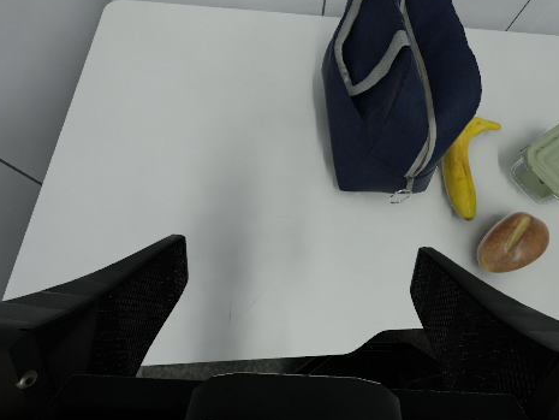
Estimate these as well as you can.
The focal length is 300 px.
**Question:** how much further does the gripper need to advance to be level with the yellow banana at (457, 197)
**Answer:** 29.6 centimeters.

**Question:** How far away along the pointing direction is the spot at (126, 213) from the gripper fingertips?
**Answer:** 25.4 centimeters.

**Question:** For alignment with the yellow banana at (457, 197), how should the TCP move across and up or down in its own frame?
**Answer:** 21.1 centimeters to the right, then 9.5 centimeters down.

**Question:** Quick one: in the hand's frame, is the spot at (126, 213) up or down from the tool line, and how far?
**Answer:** 10.0 centimeters down.

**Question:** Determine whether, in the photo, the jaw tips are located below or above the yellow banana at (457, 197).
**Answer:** Below.

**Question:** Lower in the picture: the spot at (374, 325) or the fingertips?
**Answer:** The spot at (374, 325).

